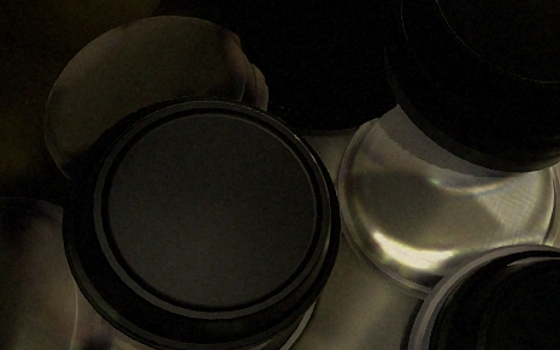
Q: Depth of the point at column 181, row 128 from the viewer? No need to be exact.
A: about 19 cm
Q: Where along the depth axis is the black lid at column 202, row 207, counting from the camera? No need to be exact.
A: about 18 cm
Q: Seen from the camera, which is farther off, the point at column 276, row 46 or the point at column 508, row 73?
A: the point at column 276, row 46
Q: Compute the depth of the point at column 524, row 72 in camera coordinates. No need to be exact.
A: about 18 cm
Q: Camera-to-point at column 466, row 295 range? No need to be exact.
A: about 18 cm
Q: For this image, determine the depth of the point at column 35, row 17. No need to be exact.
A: about 25 cm
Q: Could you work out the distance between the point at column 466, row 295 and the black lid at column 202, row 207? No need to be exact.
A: about 9 cm
